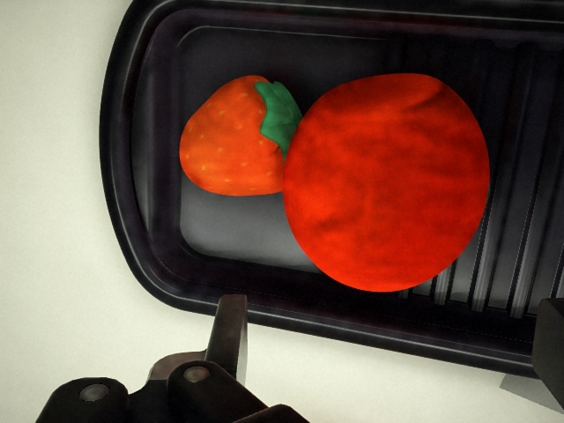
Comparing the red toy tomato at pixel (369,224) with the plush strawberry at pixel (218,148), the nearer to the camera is the red toy tomato.
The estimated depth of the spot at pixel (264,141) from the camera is 227 mm.
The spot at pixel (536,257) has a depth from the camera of 255 mm.
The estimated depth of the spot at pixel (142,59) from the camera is 259 mm.
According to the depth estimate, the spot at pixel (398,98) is 204 mm from the camera.
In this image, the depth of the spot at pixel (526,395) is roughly 278 mm.
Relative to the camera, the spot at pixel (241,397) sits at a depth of 106 mm.
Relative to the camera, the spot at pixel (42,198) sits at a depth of 322 mm.
